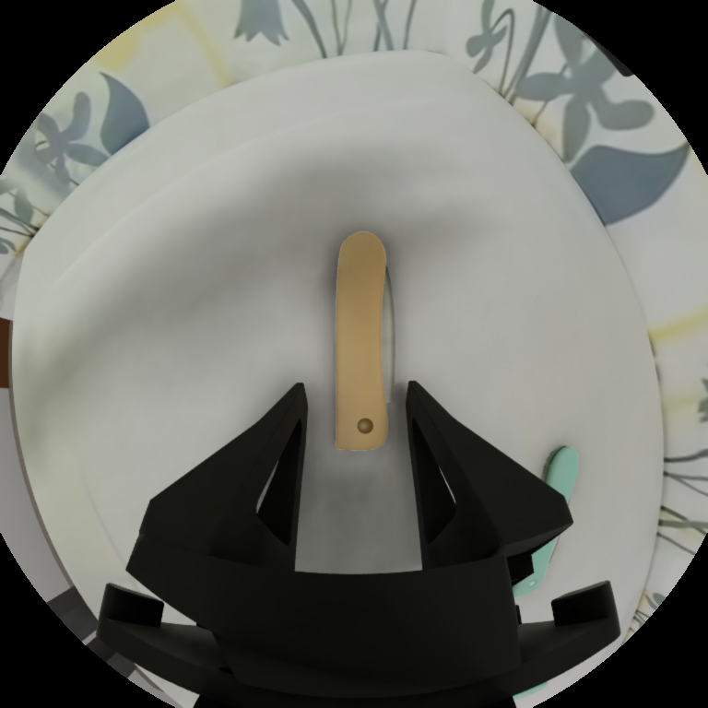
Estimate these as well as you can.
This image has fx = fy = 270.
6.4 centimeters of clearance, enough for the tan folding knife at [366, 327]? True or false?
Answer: true
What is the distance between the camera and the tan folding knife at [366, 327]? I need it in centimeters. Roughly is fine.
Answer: Looks like 12 centimeters.
